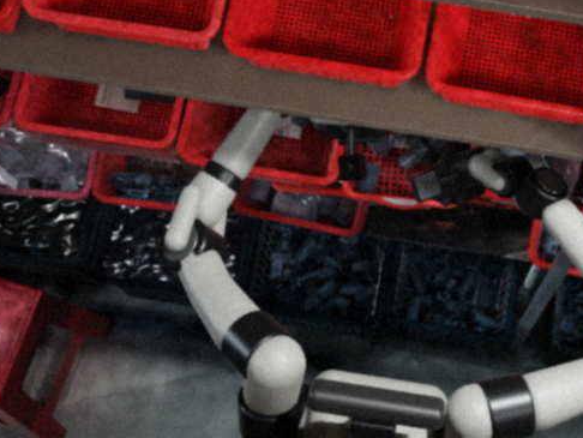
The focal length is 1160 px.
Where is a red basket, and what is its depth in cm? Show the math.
Position in the image: (44, 117)
Edge pixels: (15, 104), (177, 130)
Size in the image = sqrt((177 - 15)^2 + (130 - 104)^2) = 164 px
True size ≈ 28.5 cm
Distance from the camera = focal length * true size / size in the image = 1160 * 28.5 / 164 = 201.6 cm
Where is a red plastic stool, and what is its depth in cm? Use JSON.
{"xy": [6, 336], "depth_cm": 254.6}
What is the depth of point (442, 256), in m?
2.920
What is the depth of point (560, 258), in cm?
217.1
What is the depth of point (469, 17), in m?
1.781
